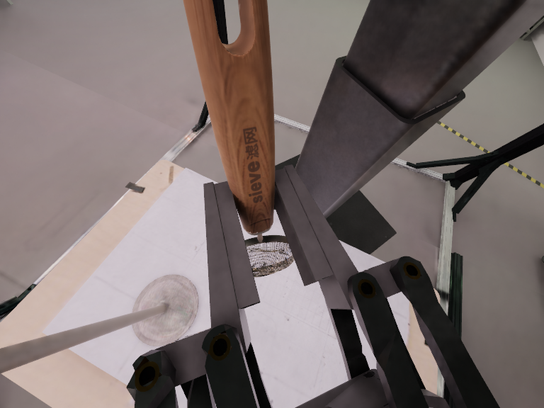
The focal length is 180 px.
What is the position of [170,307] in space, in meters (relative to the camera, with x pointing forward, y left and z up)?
(0.409, 0.235, -0.240)

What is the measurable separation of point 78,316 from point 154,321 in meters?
0.177

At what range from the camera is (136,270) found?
450mm

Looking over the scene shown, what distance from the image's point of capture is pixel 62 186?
1.153 meters

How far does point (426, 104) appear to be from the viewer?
19.7 centimetres

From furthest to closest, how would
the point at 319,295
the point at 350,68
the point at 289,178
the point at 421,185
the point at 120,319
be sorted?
the point at 421,185 → the point at 319,295 → the point at 120,319 → the point at 350,68 → the point at 289,178

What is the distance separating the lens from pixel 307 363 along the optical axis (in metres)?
0.410

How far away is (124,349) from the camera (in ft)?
1.266

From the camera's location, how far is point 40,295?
0.424m

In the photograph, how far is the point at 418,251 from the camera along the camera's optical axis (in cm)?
123.0

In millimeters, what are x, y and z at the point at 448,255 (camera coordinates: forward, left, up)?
(1206, -1208, -351)

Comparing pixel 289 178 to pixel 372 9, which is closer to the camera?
pixel 289 178

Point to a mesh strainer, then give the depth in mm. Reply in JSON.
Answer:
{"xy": [234, 93], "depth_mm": 50}

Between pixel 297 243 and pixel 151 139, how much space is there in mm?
1692

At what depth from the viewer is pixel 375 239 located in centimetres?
76.4

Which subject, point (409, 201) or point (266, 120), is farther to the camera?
point (409, 201)

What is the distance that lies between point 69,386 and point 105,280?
202mm

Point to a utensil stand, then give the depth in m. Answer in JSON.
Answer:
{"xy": [170, 308], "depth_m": 0.408}

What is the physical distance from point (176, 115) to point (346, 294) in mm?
1845
